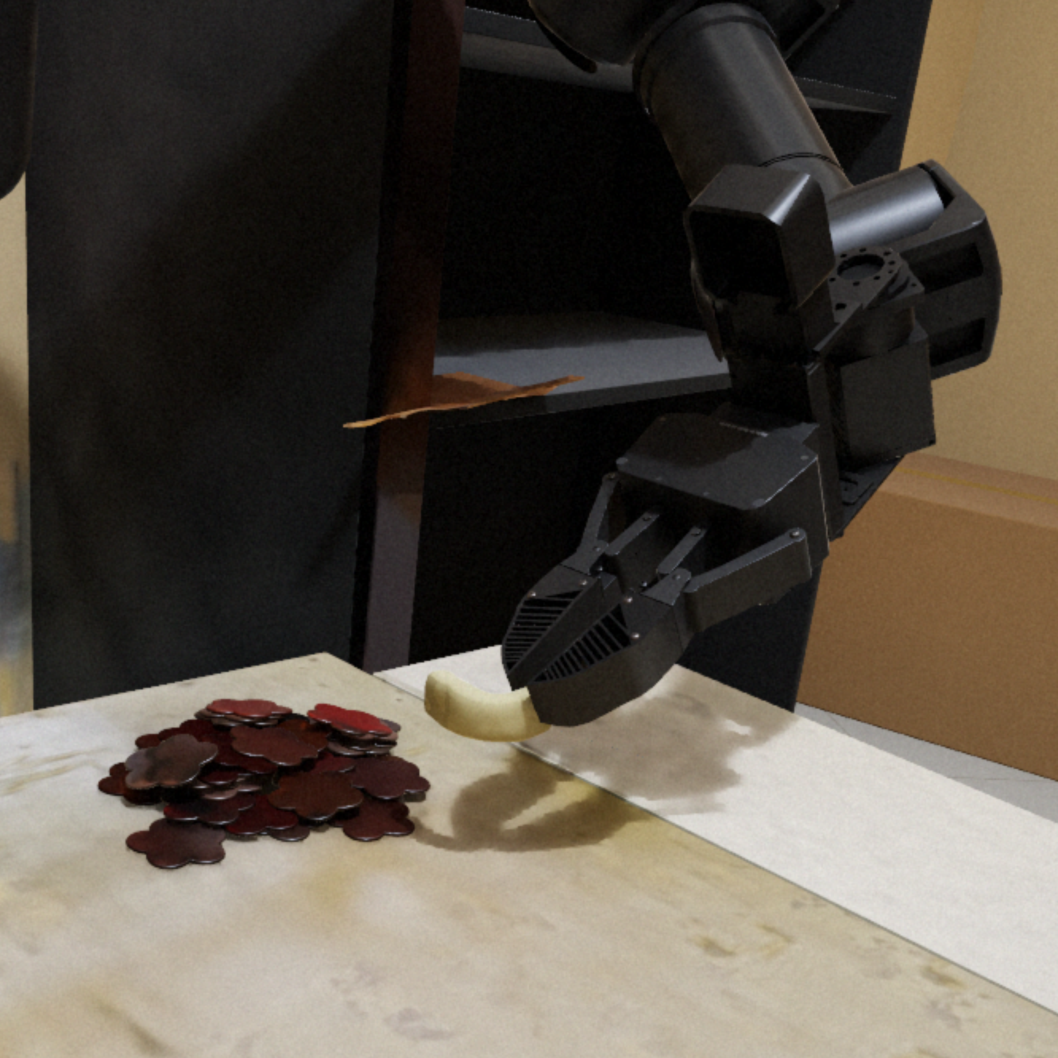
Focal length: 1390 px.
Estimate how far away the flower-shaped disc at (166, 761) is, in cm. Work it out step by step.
True size: about 4.2 cm
Edges: (124, 765), (215, 757)
Size in pixels = sqrt((215 - 124)^2 + (765 - 757)^2) = 91 px
Distance from the camera = focal length * true size / size in pixels = 1390 * 4.2 / 91 = 64.2 cm
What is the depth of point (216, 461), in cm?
113.5
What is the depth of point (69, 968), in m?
0.481
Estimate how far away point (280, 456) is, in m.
1.086
